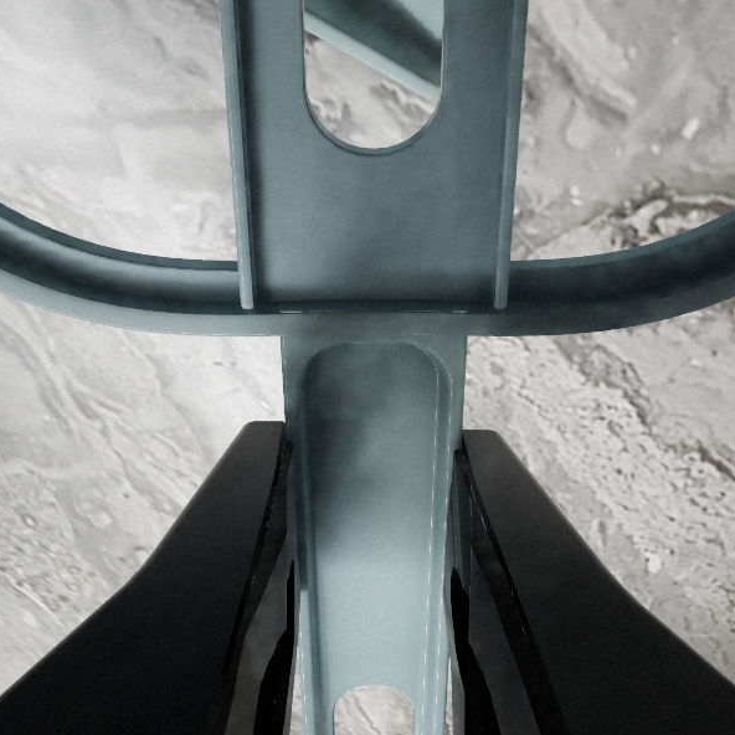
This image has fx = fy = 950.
Looking at this photo, is the point at (715, 35) or the point at (18, 226) farther from where the picture was taken? Answer: Of the point at (715, 35) and the point at (18, 226), the one with the larger depth is the point at (715, 35).
Depth to the point at (173, 359), please. Report lengths in centimeters. Answer: Along the camera's viewing axis, the point at (173, 359) is 22.9 centimeters out.
how far is it the point at (715, 35) to the point at (710, 168)
Report lengths in centimeters. Answer: The point at (715, 35) and the point at (710, 168) sit about 2.7 centimeters from each other.
Where along the depth axis is the point at (697, 267), counting from the camera in centimeters? Answer: In camera coordinates, the point at (697, 267) has a depth of 8.7 centimeters.
Compared with the point at (710, 168), is the point at (508, 50) closer to the camera? (yes/no) Answer: Yes
